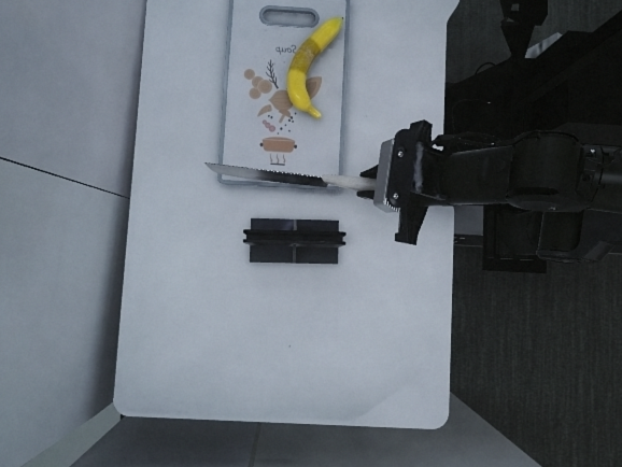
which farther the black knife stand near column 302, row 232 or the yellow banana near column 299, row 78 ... The yellow banana.
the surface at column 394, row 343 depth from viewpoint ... 76.4 centimeters.
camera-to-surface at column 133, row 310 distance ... 74.8 centimeters.
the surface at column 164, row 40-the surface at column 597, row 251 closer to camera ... The surface at column 597, row 251.
